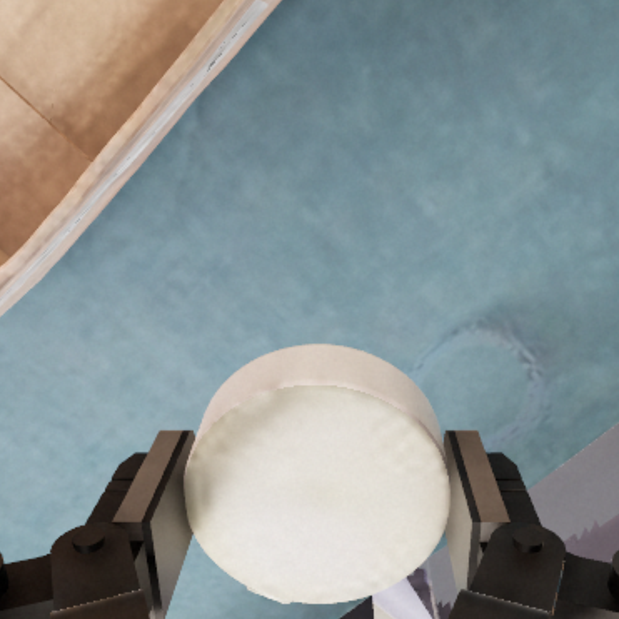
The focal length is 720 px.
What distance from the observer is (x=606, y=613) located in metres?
0.102

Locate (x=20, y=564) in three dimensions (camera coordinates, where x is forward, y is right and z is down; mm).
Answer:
(118, -48, 43)

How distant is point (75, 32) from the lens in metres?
0.310

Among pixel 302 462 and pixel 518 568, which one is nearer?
pixel 518 568

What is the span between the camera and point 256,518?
0.484 feet

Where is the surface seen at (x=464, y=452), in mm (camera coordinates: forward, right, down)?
(141, 31, 29)

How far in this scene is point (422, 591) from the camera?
564 mm

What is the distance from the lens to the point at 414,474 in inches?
5.58

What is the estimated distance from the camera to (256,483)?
14.4 cm

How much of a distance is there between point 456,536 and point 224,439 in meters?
0.050

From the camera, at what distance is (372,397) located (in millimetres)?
136

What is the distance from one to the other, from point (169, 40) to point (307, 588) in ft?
0.778

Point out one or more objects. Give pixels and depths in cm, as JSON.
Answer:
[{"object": "white round container", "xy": [336, 452], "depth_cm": 14.1}]

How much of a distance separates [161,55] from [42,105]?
55 mm

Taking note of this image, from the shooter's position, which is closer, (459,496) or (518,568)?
(518,568)

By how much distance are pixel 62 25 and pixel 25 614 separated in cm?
26.2

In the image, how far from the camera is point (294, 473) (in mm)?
143
